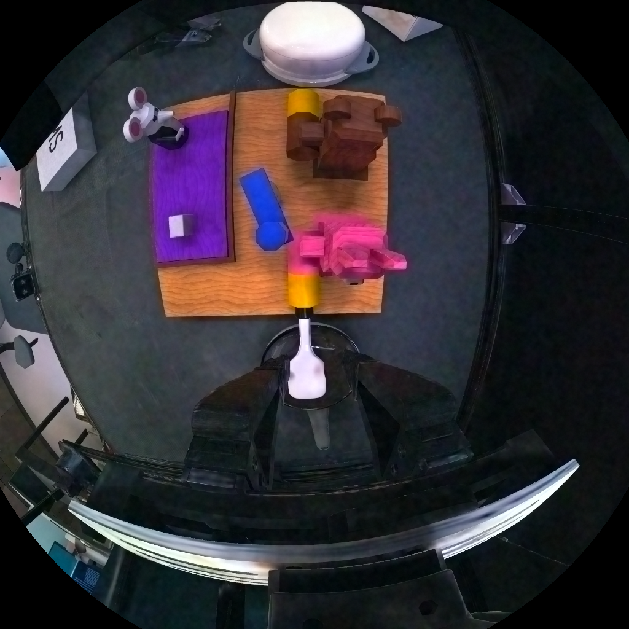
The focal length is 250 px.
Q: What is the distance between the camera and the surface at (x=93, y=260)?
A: 236 mm
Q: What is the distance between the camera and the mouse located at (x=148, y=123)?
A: 105 mm
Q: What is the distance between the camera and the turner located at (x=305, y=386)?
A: 243 mm
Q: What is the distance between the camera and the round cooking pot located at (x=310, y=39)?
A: 124 mm
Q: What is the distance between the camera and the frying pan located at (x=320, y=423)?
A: 305 mm
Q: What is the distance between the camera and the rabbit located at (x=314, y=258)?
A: 180 mm
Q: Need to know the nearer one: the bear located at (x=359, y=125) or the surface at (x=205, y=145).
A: The bear located at (x=359, y=125)
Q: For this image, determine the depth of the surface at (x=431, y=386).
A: 77 mm
